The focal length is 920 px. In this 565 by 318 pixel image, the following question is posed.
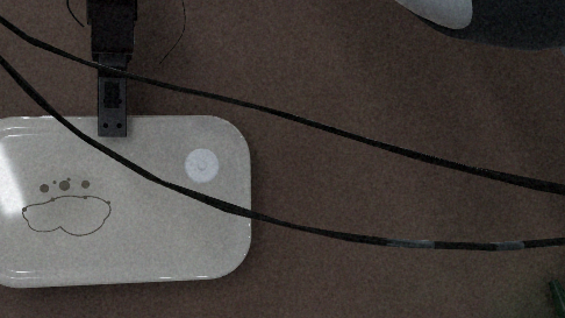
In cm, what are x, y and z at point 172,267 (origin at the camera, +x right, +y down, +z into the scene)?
(-8.1, 8.0, 67.7)

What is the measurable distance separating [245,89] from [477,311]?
271 mm

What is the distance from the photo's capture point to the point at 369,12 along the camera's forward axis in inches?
33.34

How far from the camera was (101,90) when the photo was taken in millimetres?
644

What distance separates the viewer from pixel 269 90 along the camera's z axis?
796mm

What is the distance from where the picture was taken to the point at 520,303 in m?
0.762

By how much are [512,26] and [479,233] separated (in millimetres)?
553

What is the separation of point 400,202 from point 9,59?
0.343 m

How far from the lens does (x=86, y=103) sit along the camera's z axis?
2.495ft

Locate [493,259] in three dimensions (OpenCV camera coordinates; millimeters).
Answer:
(180, 85, 773)

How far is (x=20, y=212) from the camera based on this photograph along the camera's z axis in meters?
0.655

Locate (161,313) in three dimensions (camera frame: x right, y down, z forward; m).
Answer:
(-0.093, 0.119, 0.704)

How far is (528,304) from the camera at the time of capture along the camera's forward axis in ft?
2.503

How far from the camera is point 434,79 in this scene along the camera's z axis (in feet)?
2.729

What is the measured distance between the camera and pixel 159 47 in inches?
31.21
